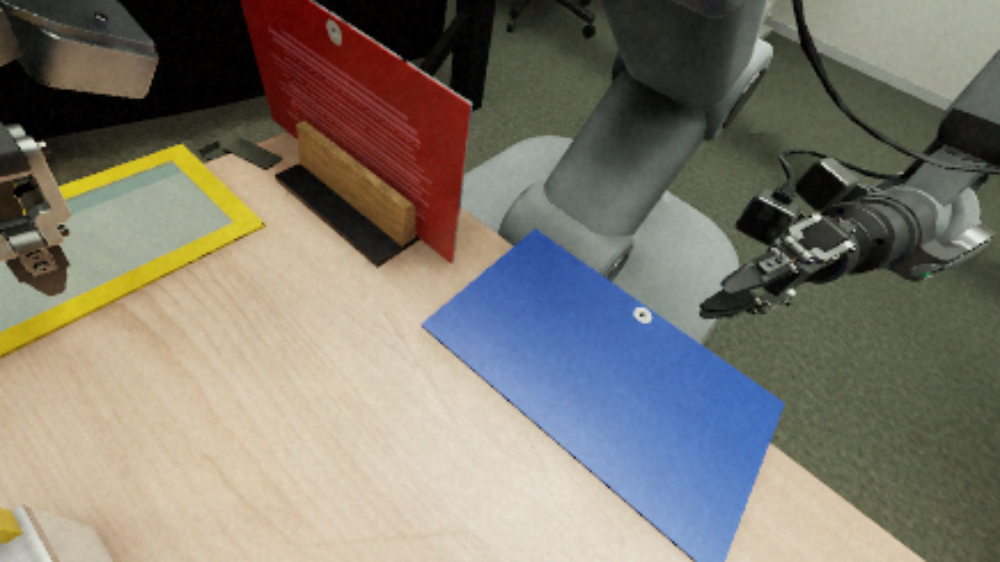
- Tell me how long the blue panel near <700, 418> is, end to end. In cm, please. No need to be exact.
= 24
- What's the depth of the blue panel near <700, 418> in this frame? In cm, please. No need to be exact.
= 31
- How far away does the wooden holder near <386, 214> sit from the point where this was shot? In cm, please. No need to be exact.
= 35
- How far off is the red panel near <336, 60> from whoever took this picture? In cm, please. No need to be exact.
= 30
